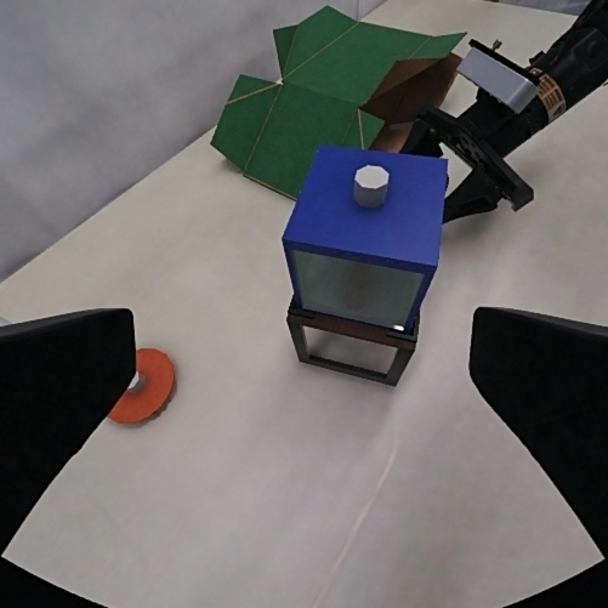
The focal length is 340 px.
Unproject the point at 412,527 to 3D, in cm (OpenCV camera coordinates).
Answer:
(8.4, 17.0, 28.0)

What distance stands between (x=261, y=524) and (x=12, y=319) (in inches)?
14.42

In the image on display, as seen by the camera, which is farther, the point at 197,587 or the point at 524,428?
the point at 197,587

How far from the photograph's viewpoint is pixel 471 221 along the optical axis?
40.8cm

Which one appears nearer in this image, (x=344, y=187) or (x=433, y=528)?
(x=344, y=187)

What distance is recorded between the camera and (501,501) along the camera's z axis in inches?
11.09

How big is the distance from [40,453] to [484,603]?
1.031ft

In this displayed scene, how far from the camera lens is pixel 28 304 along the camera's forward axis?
411 millimetres

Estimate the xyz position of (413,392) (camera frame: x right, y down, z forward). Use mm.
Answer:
(102, 80, 324)

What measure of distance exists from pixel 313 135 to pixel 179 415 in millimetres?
367

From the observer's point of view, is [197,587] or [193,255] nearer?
[197,587]

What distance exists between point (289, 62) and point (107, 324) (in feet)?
1.67

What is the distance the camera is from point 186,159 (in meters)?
0.51

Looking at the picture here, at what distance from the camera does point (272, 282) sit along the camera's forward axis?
39.4 cm

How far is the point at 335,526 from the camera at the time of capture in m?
0.28

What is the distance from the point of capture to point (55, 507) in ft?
1.02

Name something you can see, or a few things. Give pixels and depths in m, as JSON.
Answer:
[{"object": "stand", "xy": [392, 339], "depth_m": 0.244}, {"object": "lid", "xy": [352, 214], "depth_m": 0.188}, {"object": "tank", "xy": [381, 300], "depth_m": 0.213}]

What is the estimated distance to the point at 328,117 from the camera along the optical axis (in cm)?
41.4
